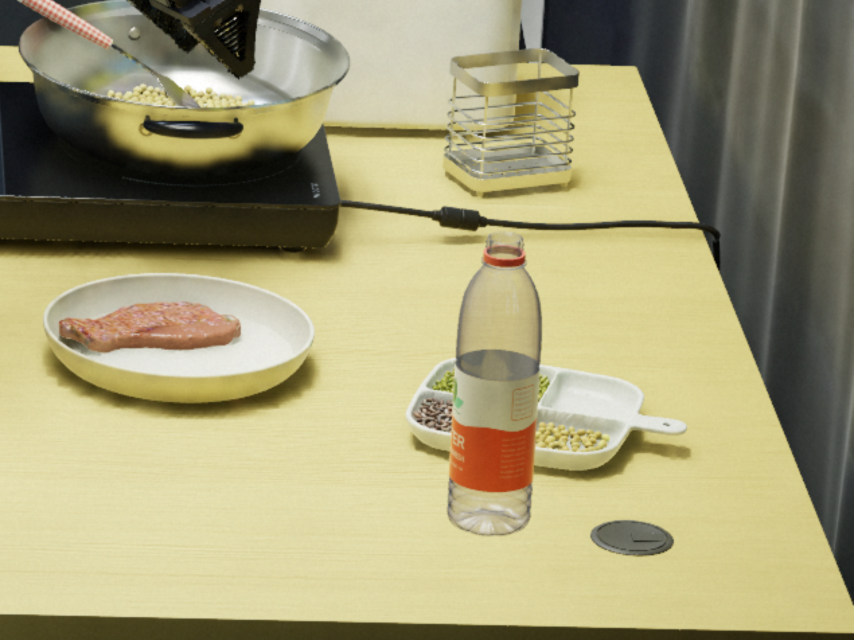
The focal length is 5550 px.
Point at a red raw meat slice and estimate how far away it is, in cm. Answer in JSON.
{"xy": [190, 327], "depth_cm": 434.9}
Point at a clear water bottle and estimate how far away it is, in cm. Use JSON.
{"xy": [496, 492], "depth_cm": 402.2}
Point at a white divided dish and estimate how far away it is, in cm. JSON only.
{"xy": [577, 410], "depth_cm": 426.3}
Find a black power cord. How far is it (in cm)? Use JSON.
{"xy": [449, 221], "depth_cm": 458.6}
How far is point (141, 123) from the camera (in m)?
4.50
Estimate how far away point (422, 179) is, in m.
4.73
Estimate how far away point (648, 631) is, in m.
3.91
